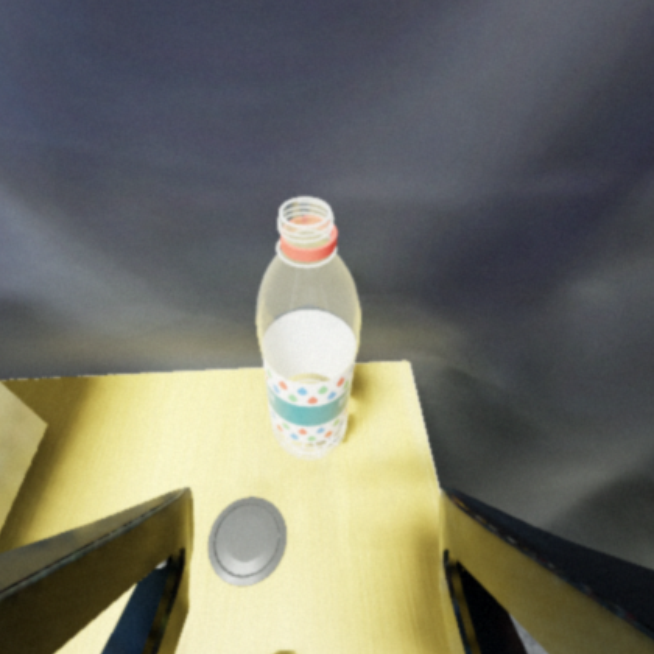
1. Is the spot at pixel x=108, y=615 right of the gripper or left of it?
Left
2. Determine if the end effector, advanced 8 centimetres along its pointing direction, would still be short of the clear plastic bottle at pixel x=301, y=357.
Yes
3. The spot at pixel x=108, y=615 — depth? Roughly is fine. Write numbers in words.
Twenty-seven centimetres
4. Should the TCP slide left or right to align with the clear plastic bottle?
Left
